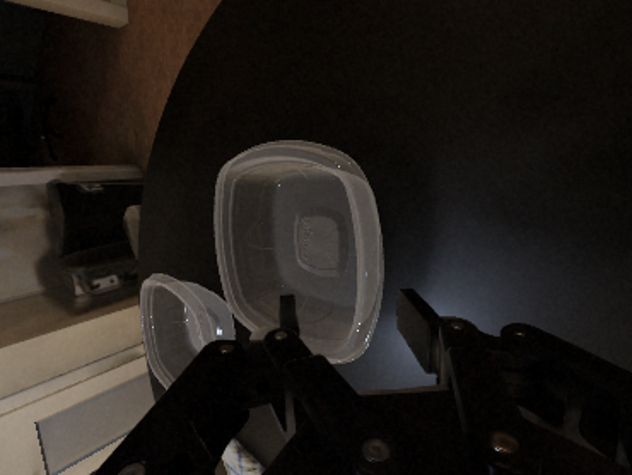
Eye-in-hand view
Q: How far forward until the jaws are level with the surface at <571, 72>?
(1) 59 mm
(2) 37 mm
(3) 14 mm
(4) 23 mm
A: 2
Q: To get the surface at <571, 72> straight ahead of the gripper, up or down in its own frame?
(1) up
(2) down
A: 1
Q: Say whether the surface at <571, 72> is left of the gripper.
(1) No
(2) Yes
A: 1
